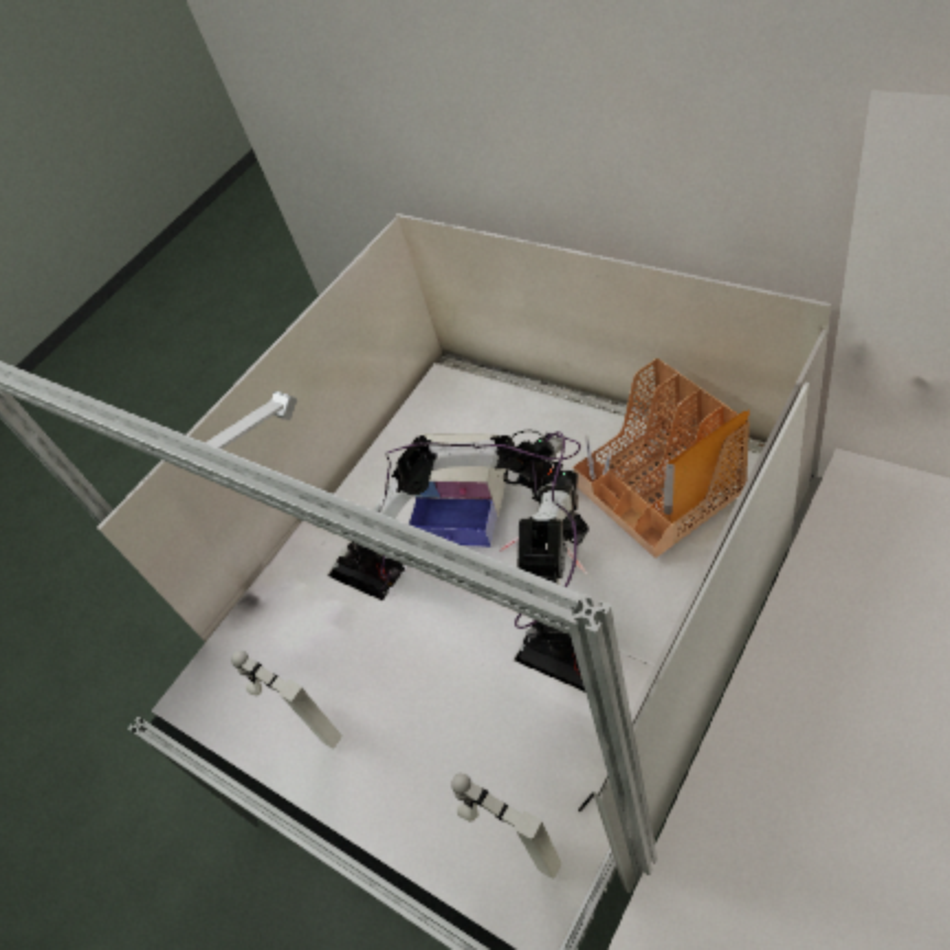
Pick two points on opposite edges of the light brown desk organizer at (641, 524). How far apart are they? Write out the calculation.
Actual size ≈ 41.0 cm
Opposite edges: (622, 527), (714, 396)
Size in pixels = √((714 - 622)² + (527 - 396)²) = 160 px
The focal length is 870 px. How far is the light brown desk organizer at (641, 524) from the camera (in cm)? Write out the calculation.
Distance from the camera = focal length · actual size / size in pixels = 870 · 41.0 / 160 = 222.9 cm
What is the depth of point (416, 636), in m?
2.27
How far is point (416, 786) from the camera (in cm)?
202.0
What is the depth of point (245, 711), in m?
2.25
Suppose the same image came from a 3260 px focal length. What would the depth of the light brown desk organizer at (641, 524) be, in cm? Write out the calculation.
Distance from the camera = focal length · actual size / size in pixels = 3260 · 41.0 / 160 = 835.4 cm
